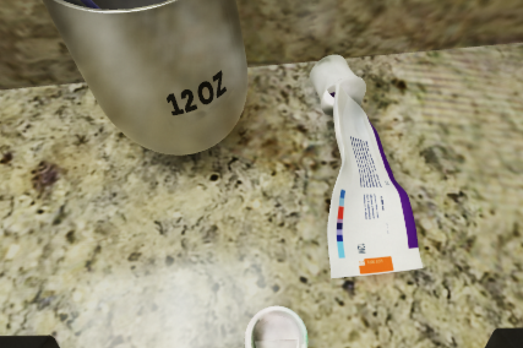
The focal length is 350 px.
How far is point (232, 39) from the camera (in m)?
0.17
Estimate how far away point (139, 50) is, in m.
0.14
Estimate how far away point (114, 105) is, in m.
0.17
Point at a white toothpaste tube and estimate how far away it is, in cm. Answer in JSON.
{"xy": [366, 210], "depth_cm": 20.7}
